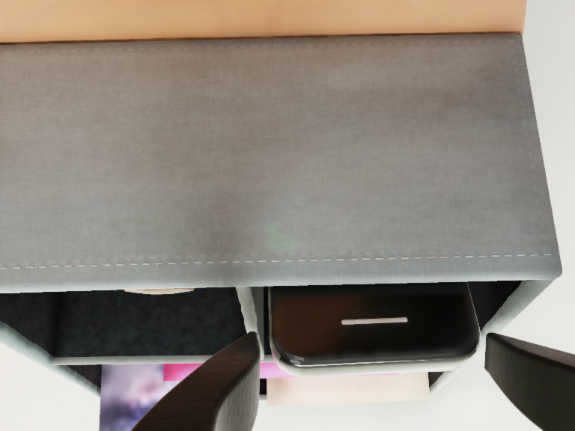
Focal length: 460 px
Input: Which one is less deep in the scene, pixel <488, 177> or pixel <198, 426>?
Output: Pixel <198, 426>.
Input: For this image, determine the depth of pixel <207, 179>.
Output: About 13.1 cm from the camera.
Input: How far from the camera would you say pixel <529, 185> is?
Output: The depth is 13.0 cm.
